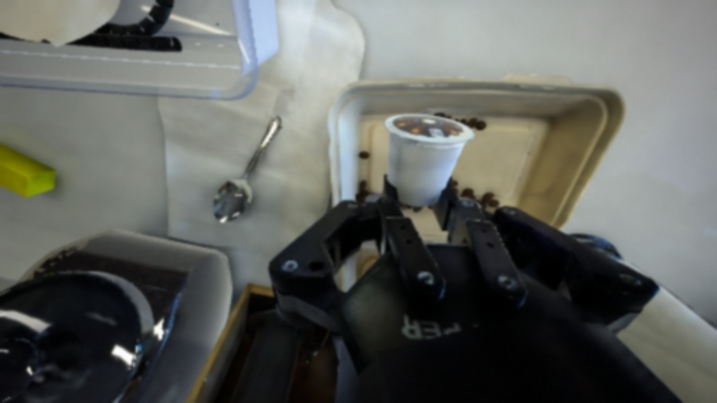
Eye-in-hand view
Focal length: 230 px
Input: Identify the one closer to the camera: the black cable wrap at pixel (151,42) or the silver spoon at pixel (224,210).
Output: the black cable wrap
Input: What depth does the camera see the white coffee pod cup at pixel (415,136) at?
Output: ~120 millimeters
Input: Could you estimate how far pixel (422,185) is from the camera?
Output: ~136 millimeters
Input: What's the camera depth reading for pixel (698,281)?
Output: ~342 millimeters
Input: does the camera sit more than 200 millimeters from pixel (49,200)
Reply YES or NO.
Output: YES
